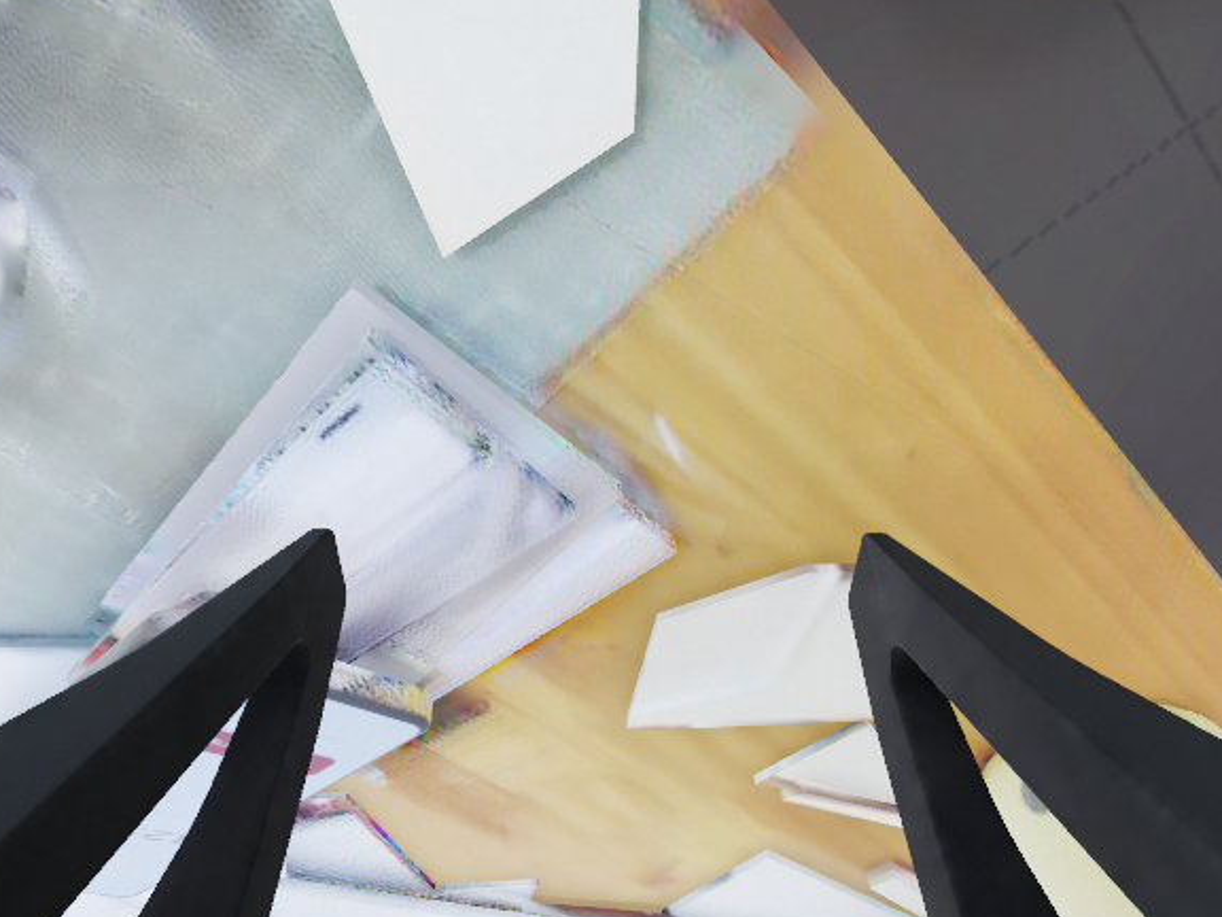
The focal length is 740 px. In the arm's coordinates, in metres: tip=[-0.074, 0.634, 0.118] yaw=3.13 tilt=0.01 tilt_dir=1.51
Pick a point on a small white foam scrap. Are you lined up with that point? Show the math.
Small white foam scrap: pixel (476, 1)
Spot straight below the gripper: (594, 352)
Error right in the picture ≈ -0.020 m
Error up in the picture ≈ 0.070 m
Picture right, in the arm's axes = (cos(yaw), sin(yaw)) = (cos(3.13), sin(3.13)) = (-1.000, 0.012)
Picture up, in the arm's axes = (-sin(yaw), cos(yaw)) = (-0.012, -1.000)
Move = error right × picture right + error up × picture up = -0.020 × (-1.000, 0.012) + 0.070 × (-0.012, -1.000) = (0.019, -0.070) m
Goal = tip + move = (-0.074, 0.634) + (0.019, -0.070) = (-0.055, 0.564) m
Distance to move = √(0.019² + (-0.070)²) = 0.073 m
Lined up (within 0.02 m)? 0.073 ≥ 0.02, so no
